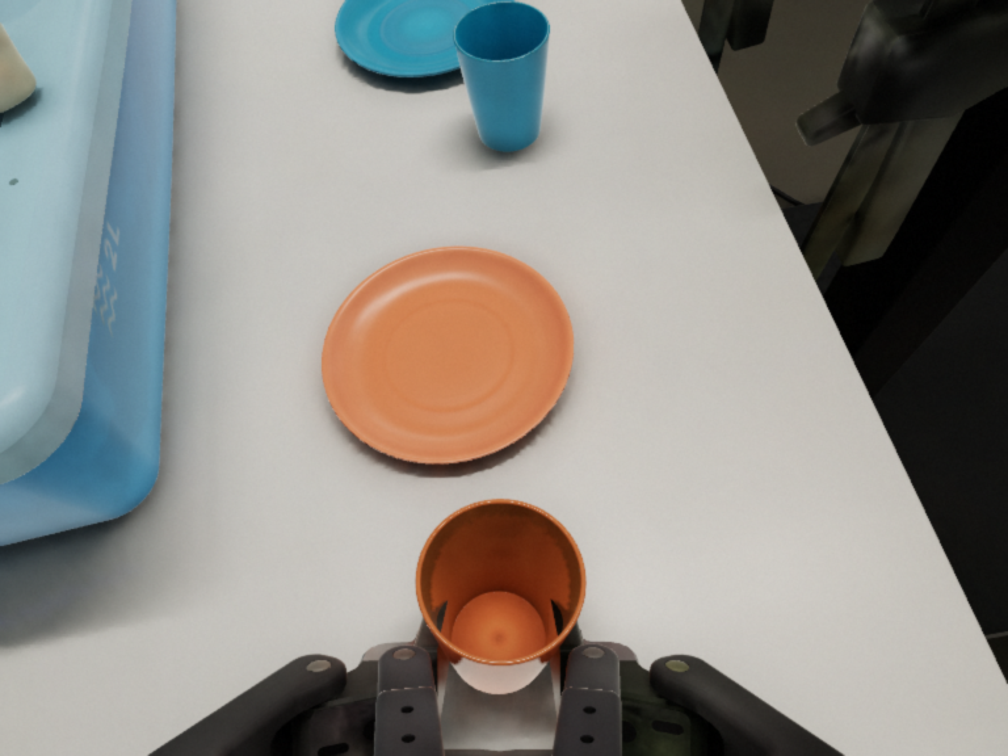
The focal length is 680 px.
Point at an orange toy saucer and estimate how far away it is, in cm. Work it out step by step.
Pixel: (483, 326)
Endpoints: (321, 354), (573, 354)
Span in pixels = 573 - 321 = 252 px
Physical span ≈ 9.8 cm
Depth = focal length * physical span / span in pixels = 680 * 9.8 / 252 = 26.4 cm
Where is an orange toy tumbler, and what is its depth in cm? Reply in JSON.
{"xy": [507, 618], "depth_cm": 20.6}
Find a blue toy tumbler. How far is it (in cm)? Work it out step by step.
Pixel: (508, 74)
Endpoints: (463, 76), (545, 76)
Span in pixels = 545 - 463 = 82 px
Physical span ≈ 3.6 cm
Depth = focal length * physical span / span in pixels = 680 * 3.6 / 82 = 29.9 cm
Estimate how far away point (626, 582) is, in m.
0.224
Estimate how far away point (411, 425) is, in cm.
25.4
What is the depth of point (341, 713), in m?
0.147
